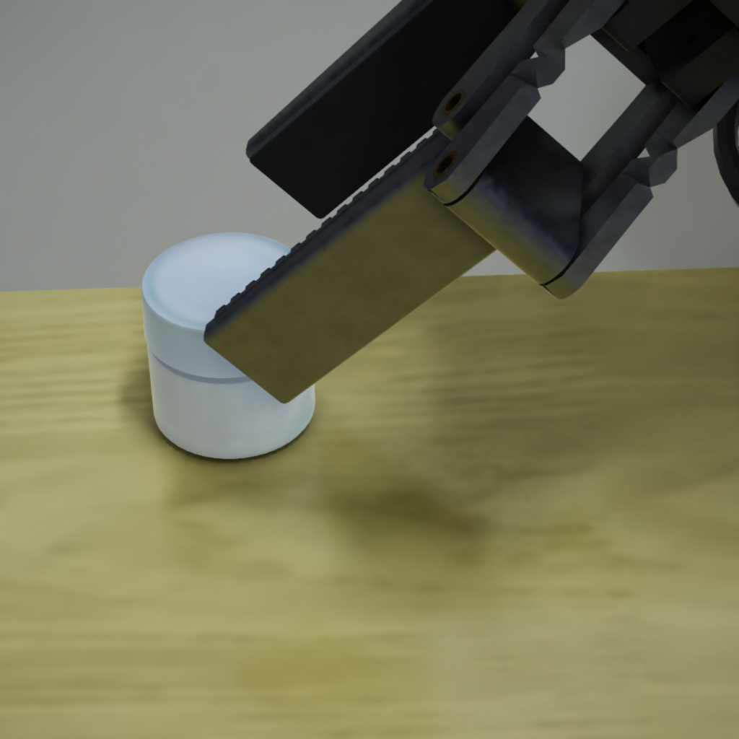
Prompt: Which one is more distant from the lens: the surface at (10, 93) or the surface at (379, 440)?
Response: surface at (10, 93)

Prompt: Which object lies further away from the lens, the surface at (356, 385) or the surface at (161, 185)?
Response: surface at (161, 185)

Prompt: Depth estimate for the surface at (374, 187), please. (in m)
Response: 0.53

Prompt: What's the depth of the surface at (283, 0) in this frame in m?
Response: 2.16

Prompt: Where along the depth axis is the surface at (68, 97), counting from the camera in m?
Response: 2.07

